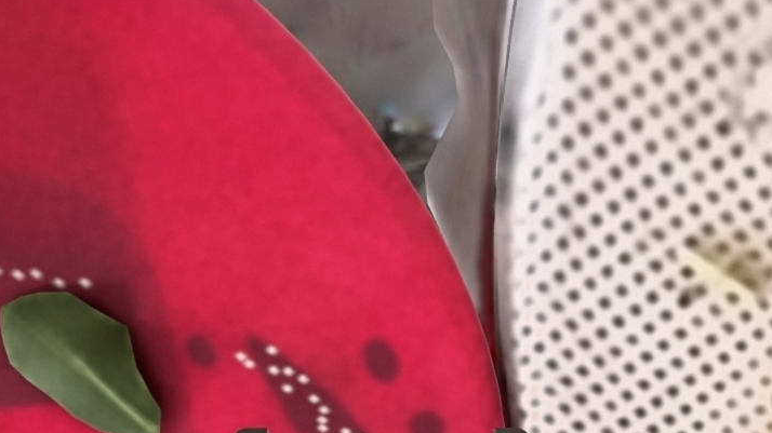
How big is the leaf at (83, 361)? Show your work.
Real size ≈ 6.0 cm
Endpoints: (0, 312), (157, 405)
Size in the image = √((157 - 0)² + (405 - 312)²) = 182 px
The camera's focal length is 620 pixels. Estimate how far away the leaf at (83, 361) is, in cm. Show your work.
Depth = focal length · real size / size in the image = 620 · 6.0 / 182 = 20.4 cm
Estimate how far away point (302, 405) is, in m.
0.215
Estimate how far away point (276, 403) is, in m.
0.215
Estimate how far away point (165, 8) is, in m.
0.181
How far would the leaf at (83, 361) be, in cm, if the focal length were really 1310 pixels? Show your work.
Depth = focal length · real size / size in the image = 1310 · 6.0 / 182 = 43.2 cm
